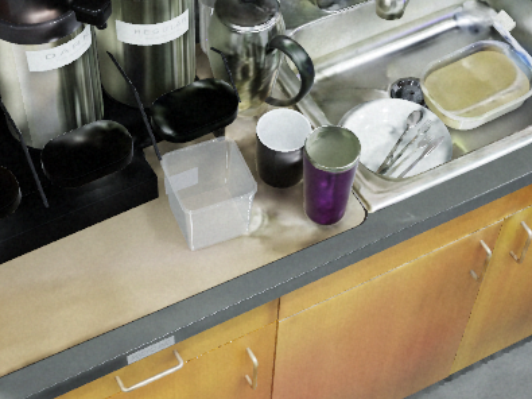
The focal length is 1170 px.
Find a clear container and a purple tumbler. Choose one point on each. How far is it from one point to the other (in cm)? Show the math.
Clear container: pixel (222, 178), depth ~ 185.7 cm
Purple tumbler: pixel (322, 183), depth ~ 173.7 cm
Offset in the image plane ~ 15.4 cm
Depth offset = 185.7 - 173.7 = 12.0 cm
Distance = sqrt(offset in the image plane**2 + depth offset**2) = sqrt(15.4**2 + 12.0**2) = 19.5 cm
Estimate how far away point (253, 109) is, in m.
1.929
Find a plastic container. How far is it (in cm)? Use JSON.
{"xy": [473, 69], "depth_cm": 216.9}
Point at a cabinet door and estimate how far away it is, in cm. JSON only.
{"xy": [412, 322], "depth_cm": 222.6}
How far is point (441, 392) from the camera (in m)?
2.665
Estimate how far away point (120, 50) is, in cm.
176.5
